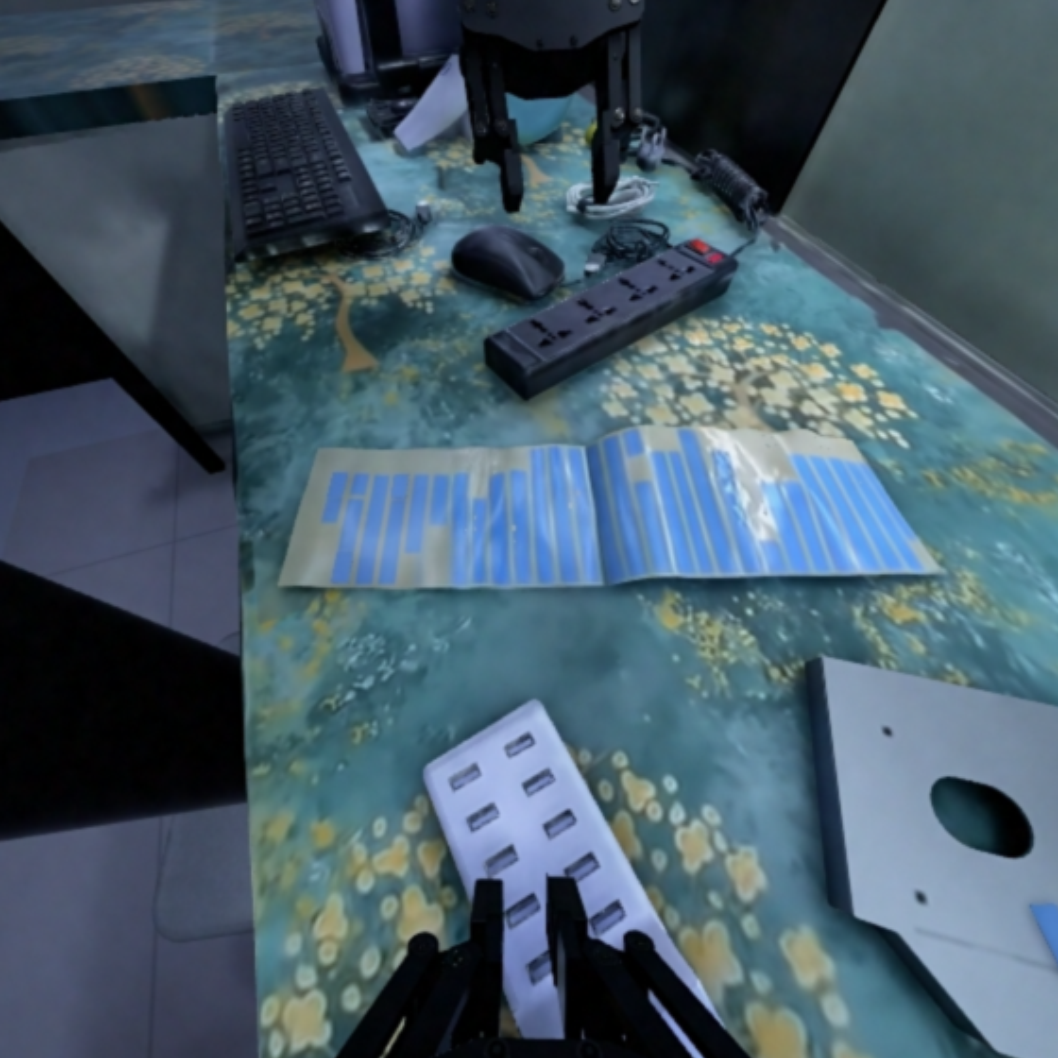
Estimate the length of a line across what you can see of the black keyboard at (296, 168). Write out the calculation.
True size ≈ 14.7 cm
Opposite edges: (228, 185), (358, 154)
Apparent size = √((358 − 228)² + (185 − 154)²) = 134 px
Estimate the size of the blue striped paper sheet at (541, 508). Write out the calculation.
True size ≈ 36.4 cm
Opposite edges: (296, 517), (887, 496)
Apparent size = √((887 − 296)² + (517 − 496)²) = 591 px
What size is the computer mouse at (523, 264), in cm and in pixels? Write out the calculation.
True size ≈ 10.3 cm
Opposite edges: (457, 240), (562, 279)
Apparent size = √((562 − 457)² + (279 − 240)²) = 112 px
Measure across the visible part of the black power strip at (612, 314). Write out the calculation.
True size ≈ 5.7 cm
Opposite edges: (597, 283), (628, 347)
Apparent size = √((628 − 597)² + (347 − 283)²) = 71 px
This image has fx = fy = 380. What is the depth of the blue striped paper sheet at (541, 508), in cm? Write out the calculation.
Depth = focal length × true size ÷ apparent size = 380 × 36.4 ÷ 591 = 23.4 cm
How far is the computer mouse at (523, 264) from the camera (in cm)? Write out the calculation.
Depth = focal length × true size ÷ apparent size = 380 × 10.3 ÷ 112 = 34.9 cm
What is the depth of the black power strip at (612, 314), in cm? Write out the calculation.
Depth = focal length × true size ÷ apparent size = 380 × 5.7 ÷ 71 = 30.5 cm
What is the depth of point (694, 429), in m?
0.248
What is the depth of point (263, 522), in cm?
24.0
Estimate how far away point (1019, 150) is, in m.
0.261
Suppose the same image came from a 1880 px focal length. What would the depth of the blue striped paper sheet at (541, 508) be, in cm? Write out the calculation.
Depth = focal length × true size ÷ apparent size = 1880 × 36.4 ÷ 591 = 115.8 cm
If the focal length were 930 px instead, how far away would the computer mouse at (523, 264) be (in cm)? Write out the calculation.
Depth = focal length × true size ÷ apparent size = 930 × 10.3 ÷ 112 = 85.5 cm
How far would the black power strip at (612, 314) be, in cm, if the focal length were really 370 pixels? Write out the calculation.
Depth = focal length × true size ÷ apparent size = 370 × 5.7 ÷ 71 = 29.7 cm
